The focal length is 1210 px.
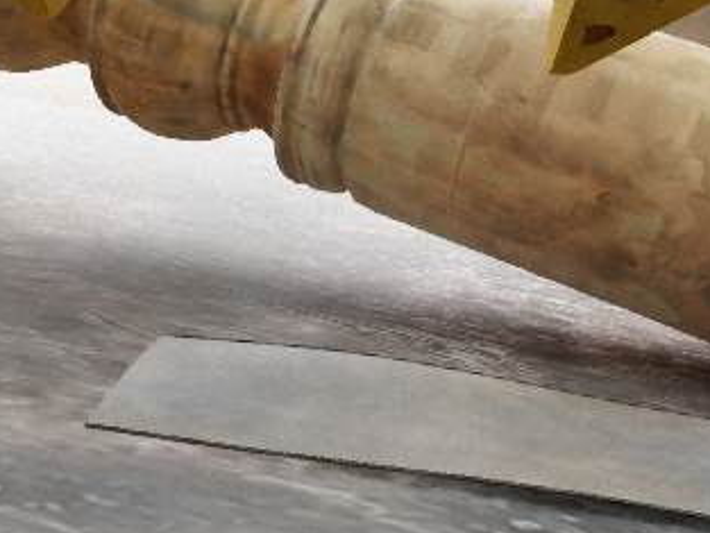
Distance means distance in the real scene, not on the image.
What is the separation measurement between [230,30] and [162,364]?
13.8 centimetres

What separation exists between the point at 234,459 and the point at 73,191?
12.24 inches

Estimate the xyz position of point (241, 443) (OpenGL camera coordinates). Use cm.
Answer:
(-2.2, -3.4, -23.4)

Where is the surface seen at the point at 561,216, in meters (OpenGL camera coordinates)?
(0.057, 0.014, -0.336)

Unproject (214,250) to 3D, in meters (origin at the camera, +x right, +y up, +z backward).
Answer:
(-0.050, 0.006, -0.428)

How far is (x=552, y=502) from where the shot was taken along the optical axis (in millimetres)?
230

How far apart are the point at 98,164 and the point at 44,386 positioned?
0.37m

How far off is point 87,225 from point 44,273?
3.42 inches

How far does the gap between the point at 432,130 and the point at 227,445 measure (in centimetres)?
14.1

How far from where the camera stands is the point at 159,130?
0.40 metres

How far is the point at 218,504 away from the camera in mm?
206

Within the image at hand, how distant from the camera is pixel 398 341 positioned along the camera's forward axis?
336mm

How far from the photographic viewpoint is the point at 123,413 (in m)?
0.24

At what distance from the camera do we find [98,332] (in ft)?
0.99

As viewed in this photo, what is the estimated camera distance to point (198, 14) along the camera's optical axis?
36.9 centimetres

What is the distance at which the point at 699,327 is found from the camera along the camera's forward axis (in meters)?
0.34

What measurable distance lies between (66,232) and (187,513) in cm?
24.1

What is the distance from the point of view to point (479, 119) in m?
0.34
